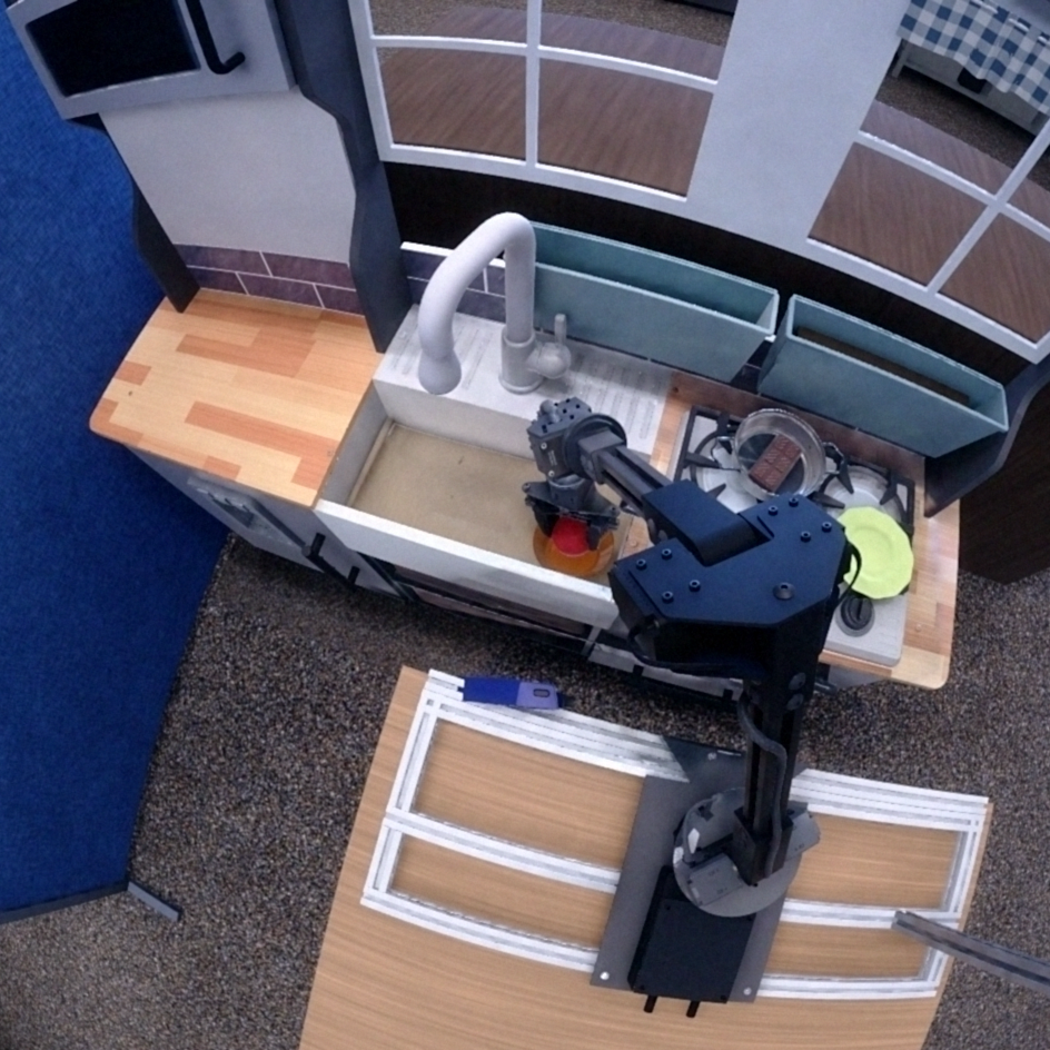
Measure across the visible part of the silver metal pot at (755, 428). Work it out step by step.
Physical size ≈ 9.7 cm
Edge pixels: (738, 428), (817, 487)
Apparent size = √((817 − 738)² + (487 − 428)²) = 99 px
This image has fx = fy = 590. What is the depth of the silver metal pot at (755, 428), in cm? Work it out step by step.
Distance = focal length × physical size ÷ apparent size = 590 × 9.7 ÷ 99 = 57.8 cm
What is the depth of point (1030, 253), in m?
0.604
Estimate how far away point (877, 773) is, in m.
1.017
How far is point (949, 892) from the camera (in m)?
0.468
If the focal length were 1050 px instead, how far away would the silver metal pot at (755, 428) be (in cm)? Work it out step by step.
Distance = focal length × physical size ÷ apparent size = 1050 × 9.7 ÷ 99 = 102.9 cm
